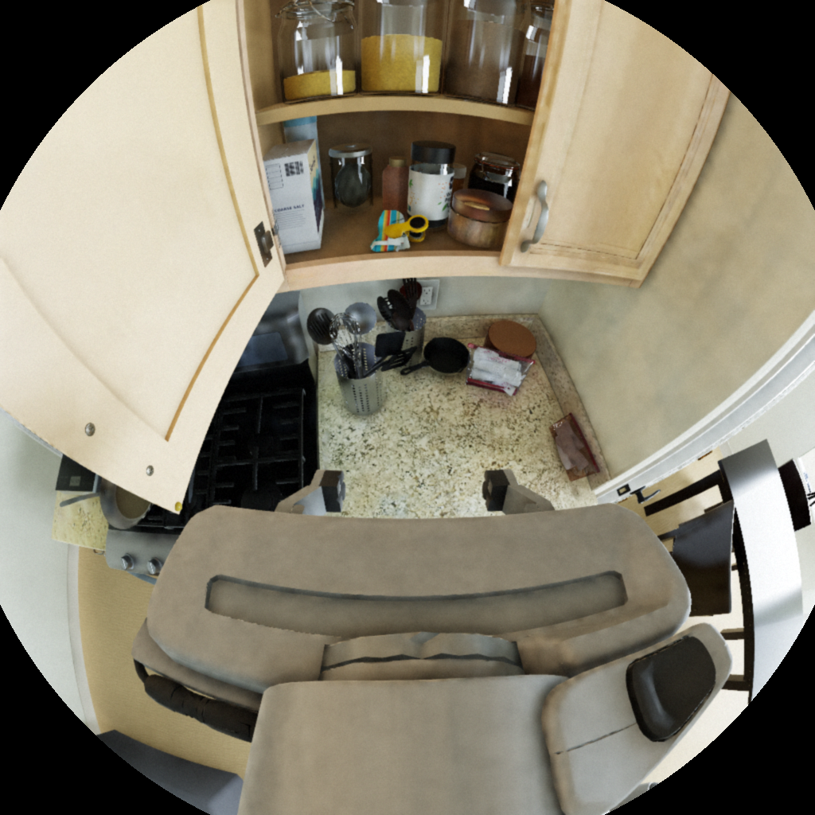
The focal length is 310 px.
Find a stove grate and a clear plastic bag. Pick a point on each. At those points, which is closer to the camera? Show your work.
Stove grate: at (217, 462), depth ≈ 73.3 cm
Clear plastic bag: at (506, 366), depth ≈ 87.7 cm
Compare the depths: 73.3 < 87.7
Closer to the camera: stove grate
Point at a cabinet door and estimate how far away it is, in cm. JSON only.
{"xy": [621, 183], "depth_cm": 31.4}
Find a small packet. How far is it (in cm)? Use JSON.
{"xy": [401, 232], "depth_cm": 44.1}
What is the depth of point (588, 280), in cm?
50.8
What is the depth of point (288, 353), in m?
0.774
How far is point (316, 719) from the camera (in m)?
0.034
